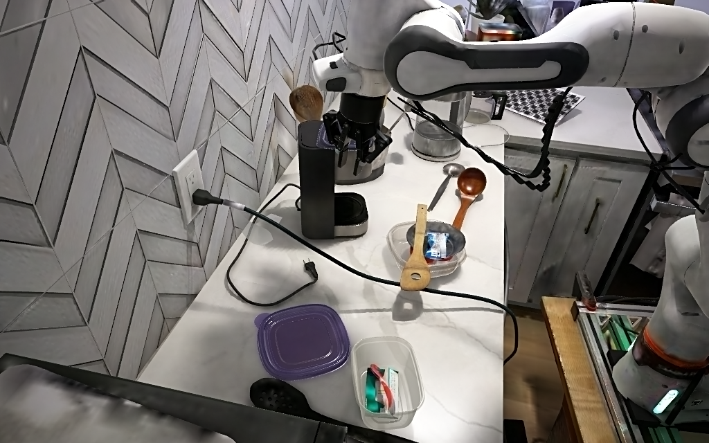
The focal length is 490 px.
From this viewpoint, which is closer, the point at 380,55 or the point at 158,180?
the point at 380,55

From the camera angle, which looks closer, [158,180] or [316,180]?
[158,180]

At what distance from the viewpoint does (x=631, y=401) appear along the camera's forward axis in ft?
3.306

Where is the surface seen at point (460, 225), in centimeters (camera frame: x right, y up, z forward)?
(26.7, -1.1, 122.6)

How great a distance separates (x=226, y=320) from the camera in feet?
3.204

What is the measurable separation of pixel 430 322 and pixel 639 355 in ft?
1.396

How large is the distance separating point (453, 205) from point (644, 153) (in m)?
0.766

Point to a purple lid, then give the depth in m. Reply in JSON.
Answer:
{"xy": [318, 329], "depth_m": 0.963}

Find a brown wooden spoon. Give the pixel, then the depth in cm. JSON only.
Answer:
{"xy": [471, 183], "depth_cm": 135.3}

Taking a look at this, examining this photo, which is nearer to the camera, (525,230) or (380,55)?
(380,55)

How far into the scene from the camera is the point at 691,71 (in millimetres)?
624

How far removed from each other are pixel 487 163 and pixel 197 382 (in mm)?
1052

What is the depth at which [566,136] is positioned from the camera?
167.1 cm

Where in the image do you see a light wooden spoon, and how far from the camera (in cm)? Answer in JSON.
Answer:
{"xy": [410, 268], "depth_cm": 101.1}

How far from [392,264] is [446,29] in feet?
1.943

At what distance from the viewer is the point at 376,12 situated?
0.688m

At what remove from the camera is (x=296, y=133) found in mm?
1485

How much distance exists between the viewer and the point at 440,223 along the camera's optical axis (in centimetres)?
114.9

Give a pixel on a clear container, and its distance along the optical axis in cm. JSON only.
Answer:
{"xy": [379, 349], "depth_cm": 87.6}

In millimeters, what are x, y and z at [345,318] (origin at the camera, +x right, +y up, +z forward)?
(-19, -197, 990)

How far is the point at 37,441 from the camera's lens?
1.327 ft
